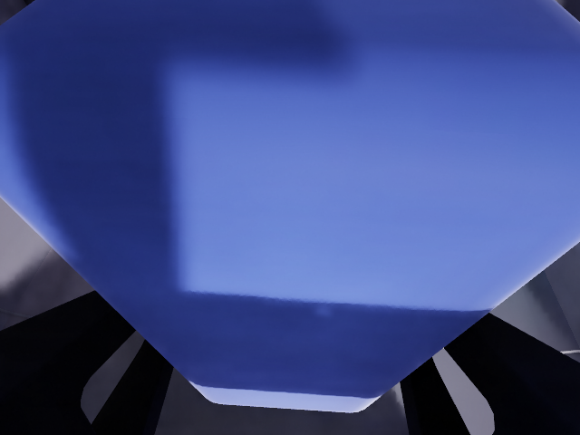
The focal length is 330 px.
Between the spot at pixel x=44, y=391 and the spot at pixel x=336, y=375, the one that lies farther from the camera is the spot at pixel x=336, y=375.
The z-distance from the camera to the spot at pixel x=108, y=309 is seven centimetres.
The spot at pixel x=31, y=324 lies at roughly six centimetres from the camera.
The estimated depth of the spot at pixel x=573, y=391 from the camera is five centimetres.
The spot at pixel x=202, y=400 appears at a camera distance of twenty-three centimetres.
